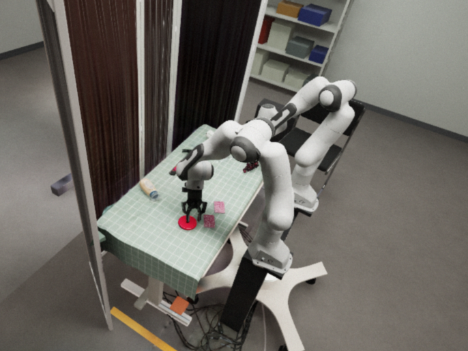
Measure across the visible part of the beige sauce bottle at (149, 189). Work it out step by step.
Actual size ≈ 15.1 cm
Edge pixels: (141, 179), (158, 199)
Apparent size = √((158 - 141)² + (199 - 179)²) = 26 px
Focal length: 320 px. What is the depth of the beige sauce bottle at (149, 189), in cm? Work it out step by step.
Depth = focal length × actual size / apparent size = 320 × 15.1 / 26 = 185.8 cm
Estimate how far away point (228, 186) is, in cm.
194.9
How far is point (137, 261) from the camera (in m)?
1.615
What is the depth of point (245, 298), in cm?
178.2
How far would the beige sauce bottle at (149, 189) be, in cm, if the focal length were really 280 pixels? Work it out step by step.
Depth = focal length × actual size / apparent size = 280 × 15.1 / 26 = 162.6 cm
